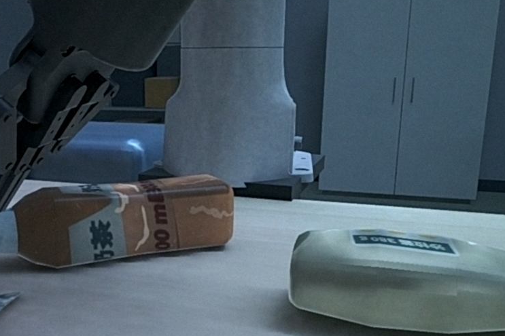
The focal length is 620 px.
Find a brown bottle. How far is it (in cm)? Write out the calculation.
Pixel: (174, 206)
Endpoints: (17, 230), (233, 211)
Size in pixels = √((233 − 17)² + (230 − 211)²) = 217 px
Actual size ≈ 15.9 cm
Distance = focal length × actual size ÷ size in pixels = 620 × 15.9 ÷ 217 = 45.4 cm
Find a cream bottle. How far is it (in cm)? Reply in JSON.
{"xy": [429, 288], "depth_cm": 30.6}
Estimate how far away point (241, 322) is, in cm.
34.5
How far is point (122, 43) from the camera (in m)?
0.285
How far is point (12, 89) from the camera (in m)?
0.284
